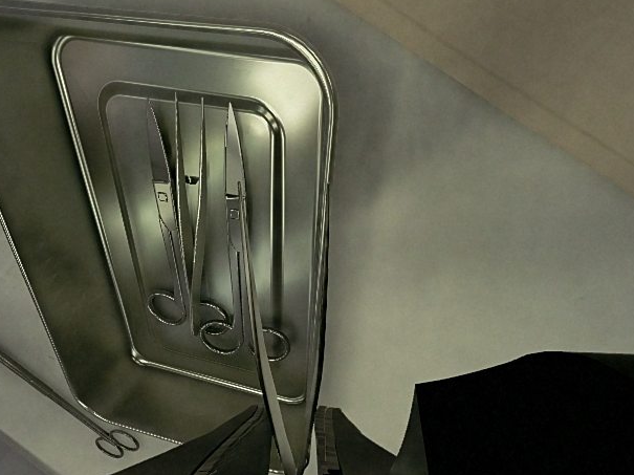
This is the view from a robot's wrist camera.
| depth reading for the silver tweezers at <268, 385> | 10.4 cm |
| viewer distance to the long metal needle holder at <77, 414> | 35.0 cm |
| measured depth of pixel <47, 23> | 16.7 cm |
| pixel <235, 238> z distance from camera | 19.8 cm |
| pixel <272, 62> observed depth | 16.0 cm |
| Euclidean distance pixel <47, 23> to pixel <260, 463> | 18.9 cm |
